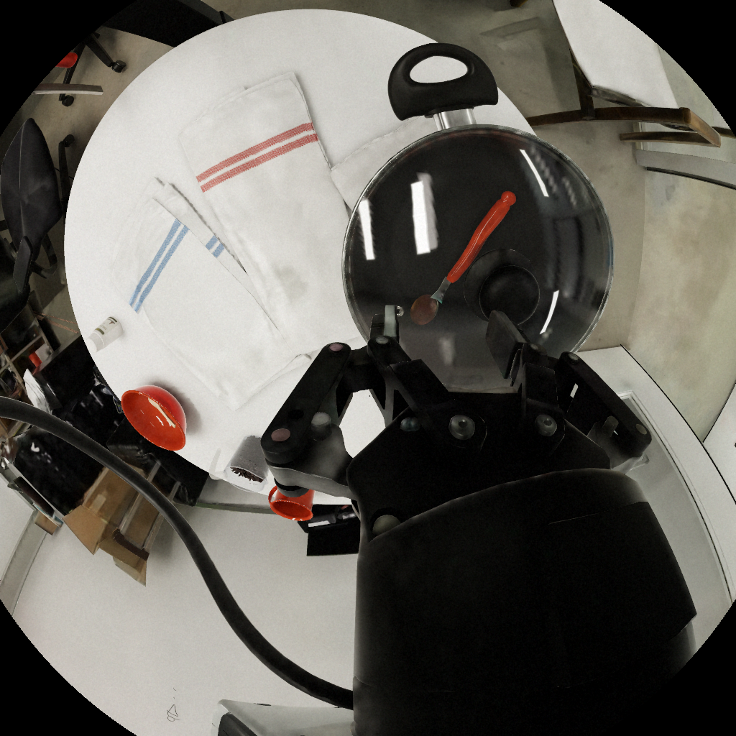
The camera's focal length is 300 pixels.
- fingertips to the white towel @ (x=259, y=167), forward component along the tool axis only? Use mm. Just the number.
= 183
- Does the white towel @ (x=259, y=167) lie left or right of the jaws?
= left
- How far do I need to slide sideways to line up with the black pot @ (x=437, y=105)? Use mm.
= 2 right
- What distance along the pointing axis separates the jaws from the black pot @ (x=437, y=105)? Use mm. Just the number.
= 78
- Quick check: point (x=483, y=287) or the clear cup @ (x=253, y=451), which is closer to the claw?
= point (x=483, y=287)
- In this picture, point (x=275, y=47) is left of the gripper or right?
= left
